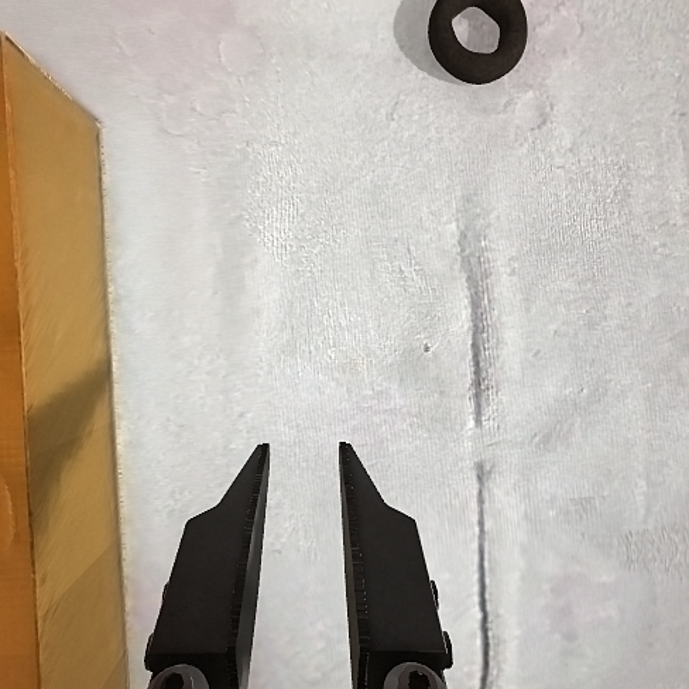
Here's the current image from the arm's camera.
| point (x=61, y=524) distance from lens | 16.0 cm. |
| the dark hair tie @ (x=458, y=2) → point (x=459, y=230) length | 10.3 cm. |
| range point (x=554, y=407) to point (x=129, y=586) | 20.6 cm. |
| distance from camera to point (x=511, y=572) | 22.1 cm. |
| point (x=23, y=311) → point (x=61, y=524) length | 7.4 cm. |
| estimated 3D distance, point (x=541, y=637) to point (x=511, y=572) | 3.3 cm. |
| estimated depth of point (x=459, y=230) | 22.5 cm. |
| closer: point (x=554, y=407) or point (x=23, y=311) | Point (x=23, y=311). |
